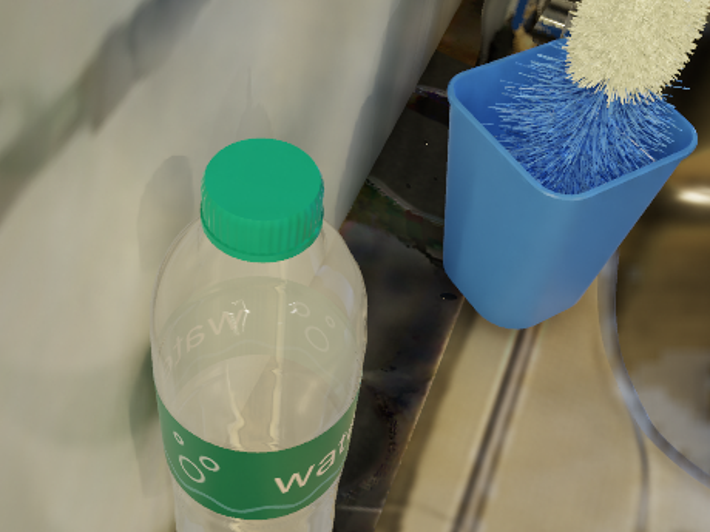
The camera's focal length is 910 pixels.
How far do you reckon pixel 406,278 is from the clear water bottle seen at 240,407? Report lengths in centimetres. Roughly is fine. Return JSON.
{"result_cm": 24}

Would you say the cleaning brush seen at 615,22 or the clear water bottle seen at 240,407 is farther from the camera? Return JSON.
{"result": "cleaning brush"}

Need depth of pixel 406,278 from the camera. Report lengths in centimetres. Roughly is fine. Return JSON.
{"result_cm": 45}

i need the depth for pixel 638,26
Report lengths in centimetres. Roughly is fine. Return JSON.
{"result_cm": 33}

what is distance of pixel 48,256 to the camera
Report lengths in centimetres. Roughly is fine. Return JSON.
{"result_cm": 18}

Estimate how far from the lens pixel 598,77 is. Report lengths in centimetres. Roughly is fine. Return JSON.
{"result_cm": 35}

